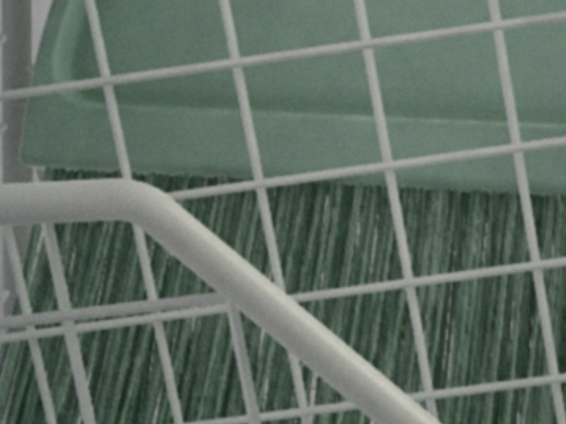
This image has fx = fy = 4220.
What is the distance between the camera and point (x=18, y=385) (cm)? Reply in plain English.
Point (x=18, y=385) sits about 55.7 cm away.

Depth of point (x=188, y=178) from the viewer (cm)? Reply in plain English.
Somewhere near 54.9 cm.

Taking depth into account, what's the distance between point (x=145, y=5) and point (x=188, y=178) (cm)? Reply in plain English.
Close to 2.5 cm.

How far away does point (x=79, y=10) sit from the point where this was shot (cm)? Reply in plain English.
Close to 56.1 cm.

